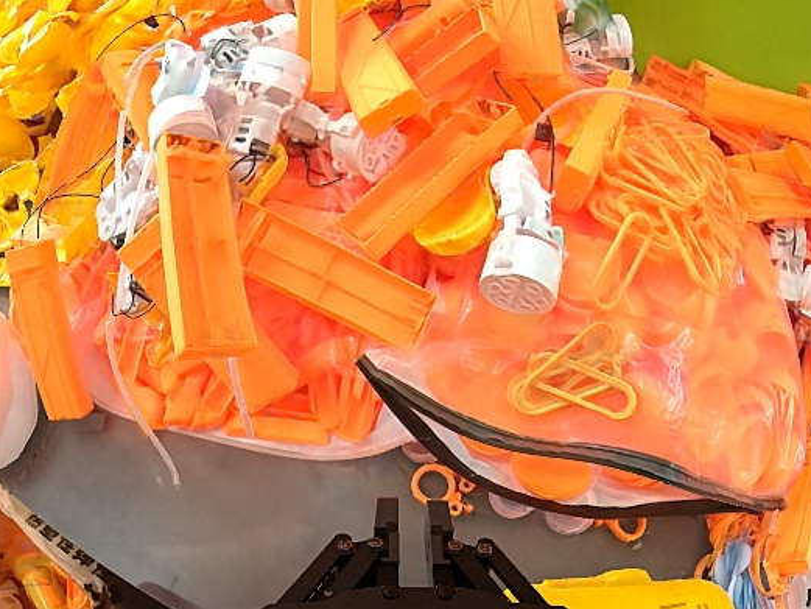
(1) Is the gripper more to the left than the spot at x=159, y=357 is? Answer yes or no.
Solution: no
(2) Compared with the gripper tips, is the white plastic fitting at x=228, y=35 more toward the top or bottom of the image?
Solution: top
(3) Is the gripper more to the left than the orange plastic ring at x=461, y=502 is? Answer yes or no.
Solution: yes
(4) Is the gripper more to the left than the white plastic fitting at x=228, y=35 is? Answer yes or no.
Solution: no
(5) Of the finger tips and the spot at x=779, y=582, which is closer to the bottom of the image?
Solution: the spot at x=779, y=582
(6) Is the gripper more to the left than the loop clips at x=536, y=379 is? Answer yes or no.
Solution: yes
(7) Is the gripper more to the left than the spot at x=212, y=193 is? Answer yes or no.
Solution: no
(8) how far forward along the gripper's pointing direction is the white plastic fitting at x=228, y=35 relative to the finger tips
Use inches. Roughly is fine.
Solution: 5 in
